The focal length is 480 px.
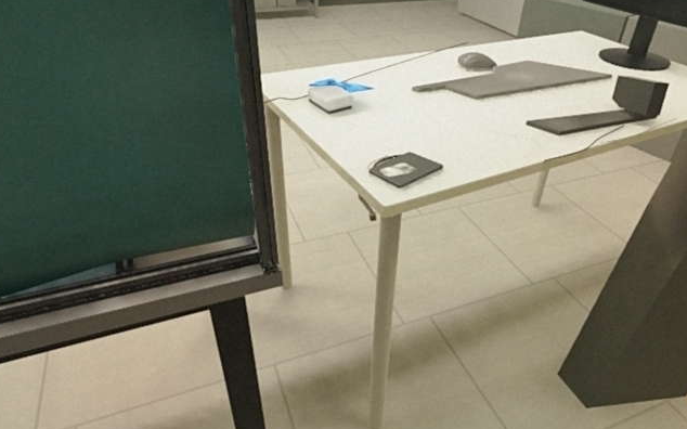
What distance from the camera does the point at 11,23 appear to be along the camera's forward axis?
1.305ft

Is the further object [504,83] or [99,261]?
[504,83]

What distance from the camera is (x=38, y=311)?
55.5 centimetres

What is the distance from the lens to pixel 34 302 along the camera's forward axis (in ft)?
1.795

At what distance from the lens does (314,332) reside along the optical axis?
58.05 inches

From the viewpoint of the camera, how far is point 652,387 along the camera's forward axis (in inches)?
48.28

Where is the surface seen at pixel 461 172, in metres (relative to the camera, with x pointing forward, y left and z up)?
(0.848, -0.211, 0.075)

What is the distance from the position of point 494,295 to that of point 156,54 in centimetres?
140.1

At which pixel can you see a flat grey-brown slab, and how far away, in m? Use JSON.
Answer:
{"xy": [475, 87], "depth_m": 1.157}

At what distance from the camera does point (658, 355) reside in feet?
3.697

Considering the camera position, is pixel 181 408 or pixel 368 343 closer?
pixel 181 408

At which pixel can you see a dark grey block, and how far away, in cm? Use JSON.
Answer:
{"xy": [639, 92], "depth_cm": 99.4}

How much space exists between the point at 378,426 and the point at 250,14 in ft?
3.479

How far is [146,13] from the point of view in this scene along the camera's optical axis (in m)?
0.426

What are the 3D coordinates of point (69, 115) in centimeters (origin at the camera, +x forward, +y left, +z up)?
(45.3, 25.2, 9.2)

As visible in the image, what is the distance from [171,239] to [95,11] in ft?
0.874

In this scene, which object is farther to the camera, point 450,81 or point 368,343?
point 368,343

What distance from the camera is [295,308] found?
5.097ft

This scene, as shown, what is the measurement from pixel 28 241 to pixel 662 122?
46.56 inches

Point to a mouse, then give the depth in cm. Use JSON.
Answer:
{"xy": [475, 60], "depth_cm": 128.1}

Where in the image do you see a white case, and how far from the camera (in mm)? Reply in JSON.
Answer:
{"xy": [324, 93], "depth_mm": 1052}
